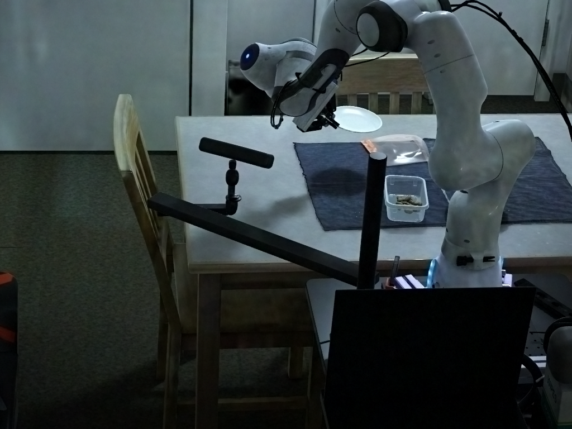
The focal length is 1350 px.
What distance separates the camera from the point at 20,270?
171.04 inches

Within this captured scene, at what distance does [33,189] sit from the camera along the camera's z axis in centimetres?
479.9

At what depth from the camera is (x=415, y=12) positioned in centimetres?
272.6

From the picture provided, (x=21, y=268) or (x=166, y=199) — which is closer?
(x=166, y=199)

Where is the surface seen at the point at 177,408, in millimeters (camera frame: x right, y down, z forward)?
(-280, 500, 3476)

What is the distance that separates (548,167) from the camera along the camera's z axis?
3.51 meters

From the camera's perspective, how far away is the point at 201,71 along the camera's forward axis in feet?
16.08

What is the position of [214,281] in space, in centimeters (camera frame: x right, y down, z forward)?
(-16.4, 15.4, 308.9)

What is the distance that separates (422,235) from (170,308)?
64.1 centimetres

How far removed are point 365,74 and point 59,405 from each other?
1258 mm

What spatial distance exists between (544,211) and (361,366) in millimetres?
1080

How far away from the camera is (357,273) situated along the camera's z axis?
2.60m

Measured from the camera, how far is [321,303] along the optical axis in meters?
2.96

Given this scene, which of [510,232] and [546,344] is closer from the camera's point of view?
[546,344]

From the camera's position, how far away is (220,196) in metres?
3.30

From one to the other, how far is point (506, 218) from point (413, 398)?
937mm

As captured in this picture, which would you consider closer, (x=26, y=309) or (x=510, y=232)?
(x=510, y=232)

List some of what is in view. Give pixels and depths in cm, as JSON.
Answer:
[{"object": "chair", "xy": [143, 182], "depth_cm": 347.9}]
